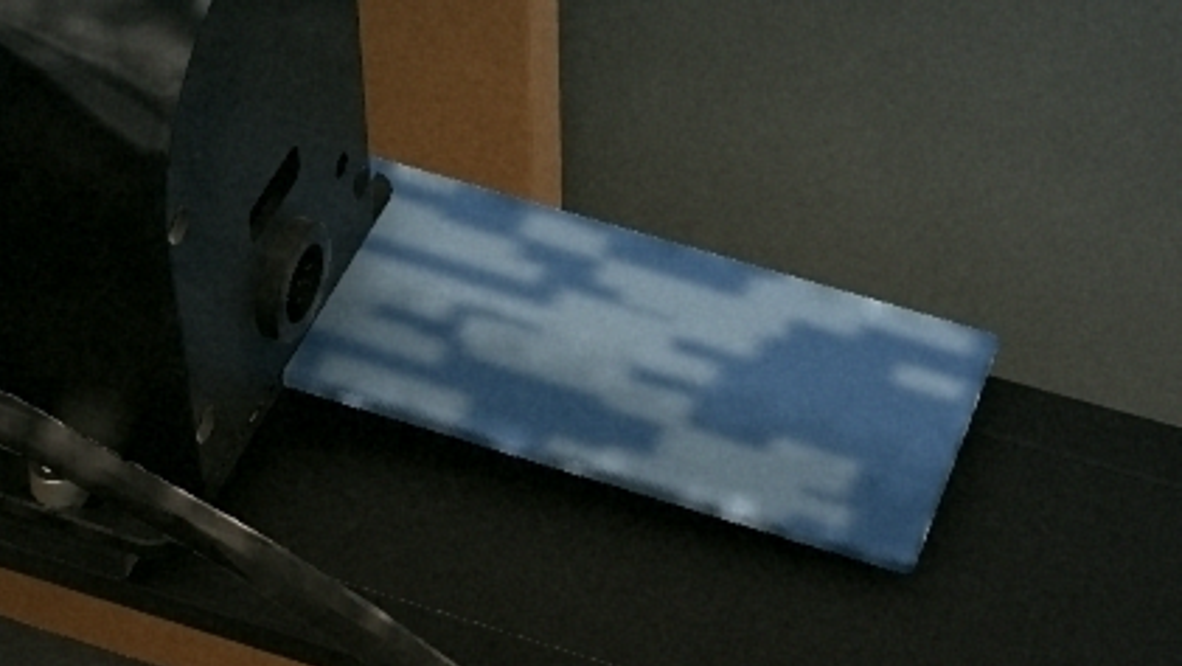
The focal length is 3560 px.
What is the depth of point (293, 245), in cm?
50.1
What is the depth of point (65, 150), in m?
0.463
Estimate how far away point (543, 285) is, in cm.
53.1
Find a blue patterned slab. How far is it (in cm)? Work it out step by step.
Location: (866, 389)
Edge pixels: (345, 271), (956, 456)
Size in pixels = sqrt((956 - 345)^2 + (456 - 271)^2) = 638 px
Actual size: about 9.5 cm
Depth = focal length * actual size / size in pixels = 3560 * 9.5 / 638 = 53.0 cm
